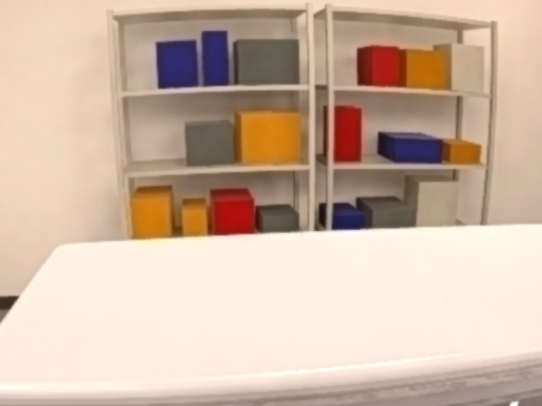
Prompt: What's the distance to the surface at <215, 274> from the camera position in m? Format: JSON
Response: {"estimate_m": 0.209}

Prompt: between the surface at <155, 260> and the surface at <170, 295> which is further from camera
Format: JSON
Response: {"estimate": "surface at <155, 260>"}

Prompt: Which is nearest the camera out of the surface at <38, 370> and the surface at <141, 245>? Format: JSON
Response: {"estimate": "surface at <38, 370>"}

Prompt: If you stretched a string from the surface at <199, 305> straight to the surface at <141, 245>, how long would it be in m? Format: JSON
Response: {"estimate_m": 0.079}

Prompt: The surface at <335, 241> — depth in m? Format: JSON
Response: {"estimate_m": 0.252}

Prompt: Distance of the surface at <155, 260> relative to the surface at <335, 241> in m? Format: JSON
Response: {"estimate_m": 0.090}

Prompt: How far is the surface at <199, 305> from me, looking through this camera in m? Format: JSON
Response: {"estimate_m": 0.180}

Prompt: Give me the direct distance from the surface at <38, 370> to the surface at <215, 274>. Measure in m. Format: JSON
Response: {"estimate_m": 0.092}

